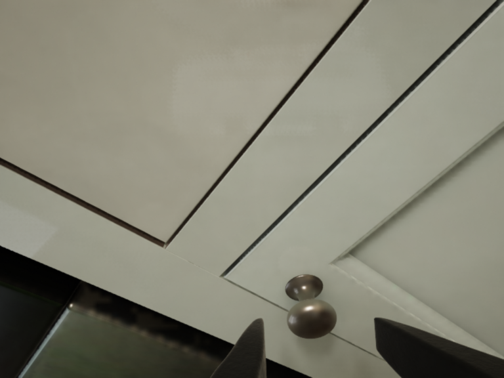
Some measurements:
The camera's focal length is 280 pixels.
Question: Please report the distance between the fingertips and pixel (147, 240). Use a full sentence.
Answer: The Euclidean distance from the gripper fingertips to pixel (147, 240) is 11.0 cm.

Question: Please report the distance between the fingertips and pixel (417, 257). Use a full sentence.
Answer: The Euclidean distance from the gripper fingertips to pixel (417, 257) is 9.9 cm.

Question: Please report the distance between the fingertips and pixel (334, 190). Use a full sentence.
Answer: The Euclidean distance from the gripper fingertips to pixel (334, 190) is 7.3 cm.

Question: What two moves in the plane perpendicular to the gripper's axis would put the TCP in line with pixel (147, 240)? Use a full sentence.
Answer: Aligning the claw with pixel (147, 240) in the tool frame takes 9.8 cm left and 4.4 cm up.

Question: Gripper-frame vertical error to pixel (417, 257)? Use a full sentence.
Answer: In the tool frame, the vertical correction needed to align with pixel (417, 257) is 3.0 cm up.

